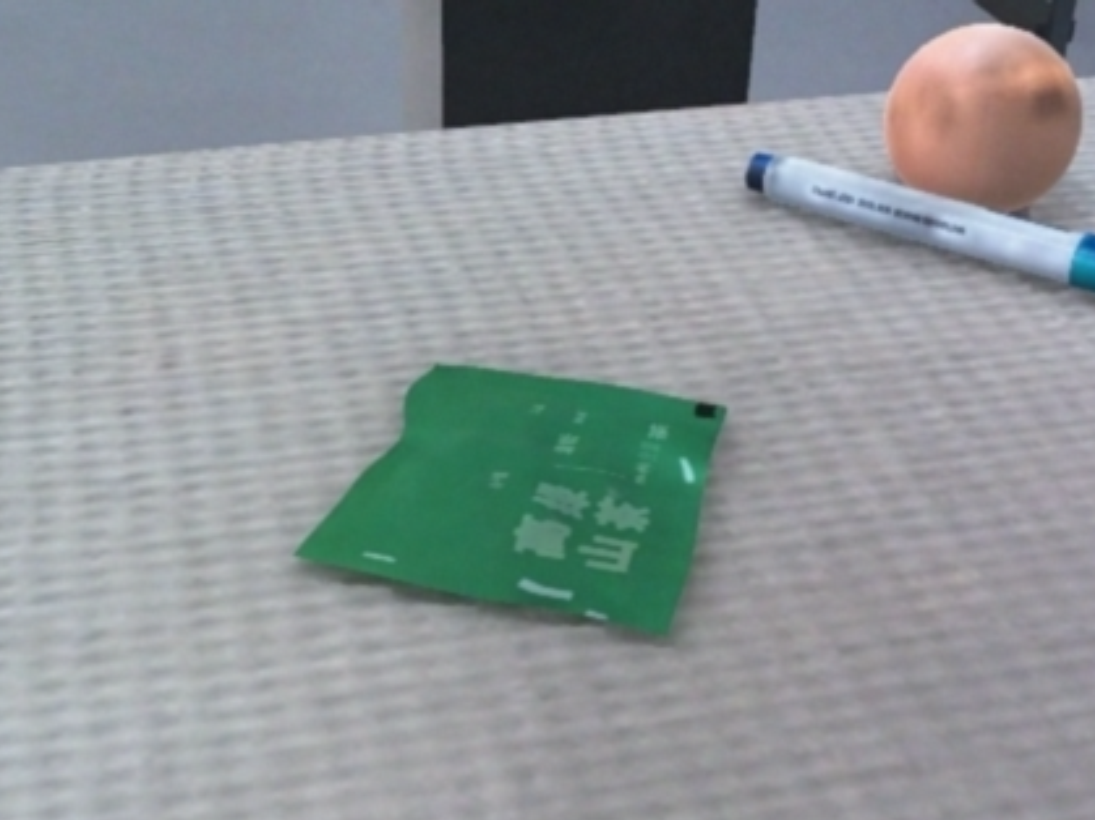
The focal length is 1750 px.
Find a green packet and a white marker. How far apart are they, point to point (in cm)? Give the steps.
Green packet: at (589, 460), depth ≈ 43.6 cm
White marker: at (879, 207), depth ≈ 55.1 cm
Difference across the image ≈ 12.6 cm
Depth difference = 55.1 − 43.6 = 11.5 cm
Straight-line distance = √(difference across the image² + depth difference²) = √(12.6² + 11.5²) = 17.1 cm
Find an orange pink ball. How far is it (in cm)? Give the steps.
Location: (1025, 113)
Opposite edges: (891, 88), (1079, 139)
Size in pixels = √((1079 − 891)² + (139 − 88)²) = 195 px
Actual size ≈ 6.0 cm
Depth = focal length × actual size / size in pixels = 1750 × 6.0 / 195 = 53.8 cm
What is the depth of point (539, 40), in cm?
76.0
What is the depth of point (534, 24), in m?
0.76
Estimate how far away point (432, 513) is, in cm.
41.7
